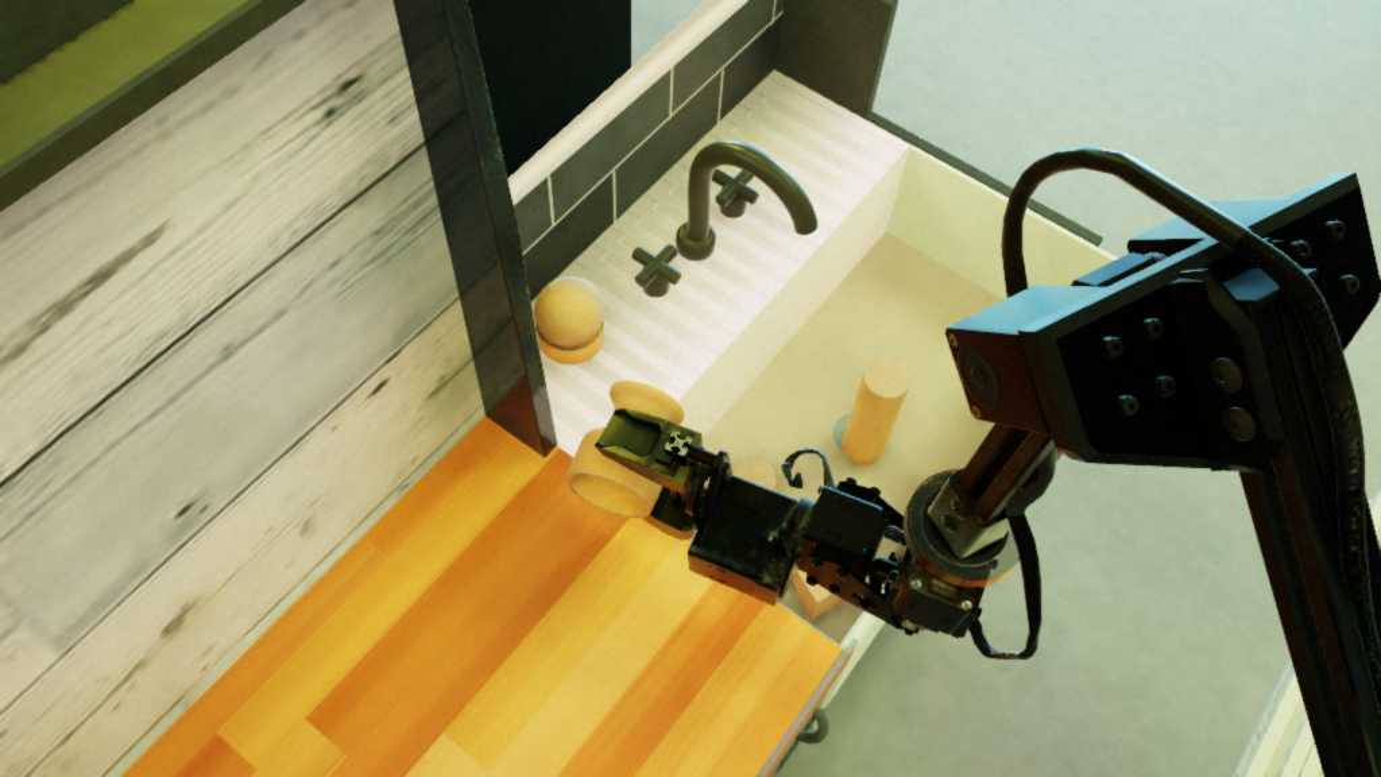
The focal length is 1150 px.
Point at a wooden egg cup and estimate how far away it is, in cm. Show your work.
Pixel: (608, 493)
Opposite edges: (578, 448), (644, 517)
Span in the image = √((644 − 578)² + (517 − 448)²) = 95 px
True span ≈ 4.9 cm
Distance = focal length × true span ÷ span in the image = 1150 × 4.9 ÷ 95 = 59.3 cm
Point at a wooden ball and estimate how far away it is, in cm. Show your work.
Pixel: (567, 310)
Opposite edges: (544, 286), (593, 335)
Span in the image = √((593 − 544)² + (335 − 286)²) = 69 px
True span ≈ 4.0 cm
Distance = focal length × true span ÷ span in the image = 1150 × 4.0 ÷ 69 = 66.7 cm
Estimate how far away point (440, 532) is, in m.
0.643
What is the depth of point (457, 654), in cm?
60.6
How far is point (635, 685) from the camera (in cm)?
60.2
